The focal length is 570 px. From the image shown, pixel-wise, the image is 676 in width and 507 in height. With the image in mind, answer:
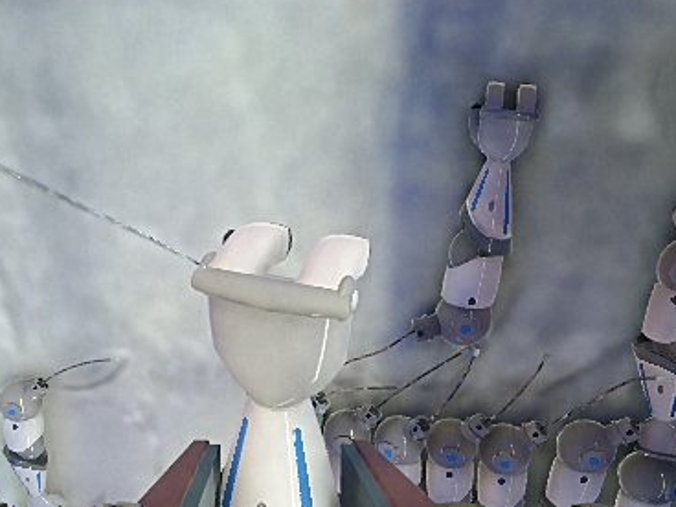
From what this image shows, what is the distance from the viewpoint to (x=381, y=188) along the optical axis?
0.38 metres

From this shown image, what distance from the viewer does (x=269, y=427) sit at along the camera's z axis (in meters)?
0.10

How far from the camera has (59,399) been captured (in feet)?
1.45

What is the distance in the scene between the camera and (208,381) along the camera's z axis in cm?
41.6

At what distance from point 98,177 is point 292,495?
0.34 metres

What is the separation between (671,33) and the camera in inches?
13.63

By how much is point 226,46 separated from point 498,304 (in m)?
0.23

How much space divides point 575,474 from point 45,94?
16.92 inches

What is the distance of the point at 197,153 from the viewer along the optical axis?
0.38 meters

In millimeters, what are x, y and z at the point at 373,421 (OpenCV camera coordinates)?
(21, 121, 385)

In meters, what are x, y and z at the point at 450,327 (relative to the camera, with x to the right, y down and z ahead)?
(0.065, 0.051, 0.358)

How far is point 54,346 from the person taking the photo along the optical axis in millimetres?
422

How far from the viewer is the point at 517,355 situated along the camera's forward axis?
39.2cm

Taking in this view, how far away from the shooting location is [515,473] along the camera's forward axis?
377 millimetres

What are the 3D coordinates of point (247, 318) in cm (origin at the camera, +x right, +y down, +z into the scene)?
(-1.7, 1.3, 9.9)
